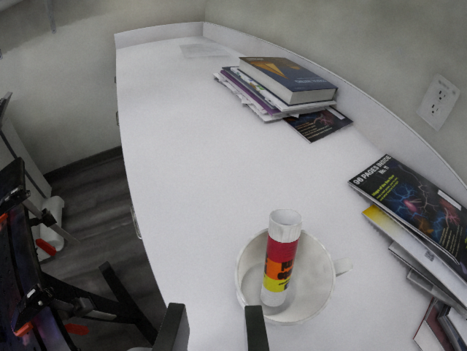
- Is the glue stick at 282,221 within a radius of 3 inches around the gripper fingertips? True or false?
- False.
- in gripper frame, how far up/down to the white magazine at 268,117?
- Move the gripper 5.4 inches up.
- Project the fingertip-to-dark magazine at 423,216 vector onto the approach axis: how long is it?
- Looks like 6.8 inches.
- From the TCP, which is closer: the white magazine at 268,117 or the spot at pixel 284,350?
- Go with the spot at pixel 284,350.
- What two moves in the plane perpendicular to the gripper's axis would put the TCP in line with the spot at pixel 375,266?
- The gripper should go 9.1 inches right and 4.1 inches down.
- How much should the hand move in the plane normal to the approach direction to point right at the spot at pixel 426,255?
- The alignment correction needed for the spot at pixel 426,255 in the gripper's own frame is 12.3 inches right and 3.1 inches down.
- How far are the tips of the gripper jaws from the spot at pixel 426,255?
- Looks like 13.5 inches.
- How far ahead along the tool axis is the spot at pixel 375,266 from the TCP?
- That'd be 6.1 inches.
